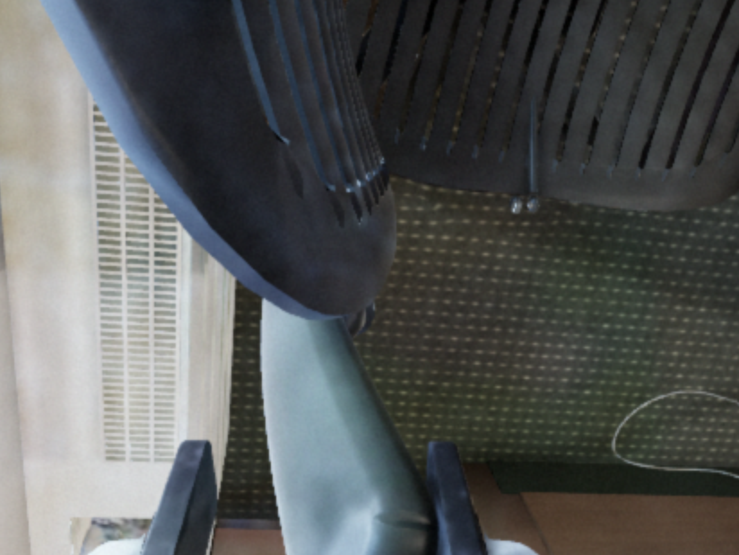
Question: Is the spot at (641, 361) at a shallower depth than the spot at (212, 128)? Answer yes or no.
Answer: no

Question: Looking at this photo, what's the depth of the black chair at (210, 151), in meters?
Answer: ~0.106 m

Question: Which one is closer to the lens, the spot at (585, 424) or the spot at (302, 263), in this image?
Answer: the spot at (302, 263)

Question: For the spot at (391, 288) and the spot at (212, 512), which is farther from the camera?
Answer: the spot at (391, 288)

Question: How far does the spot at (476, 255) lie from the point of view of this shot, in meters?
Answer: ~1.043 m

Question: Tell me the distance between the black chair at (210, 151) and the spot at (476, 255). Measure in meters.
Answer: ~0.962 m

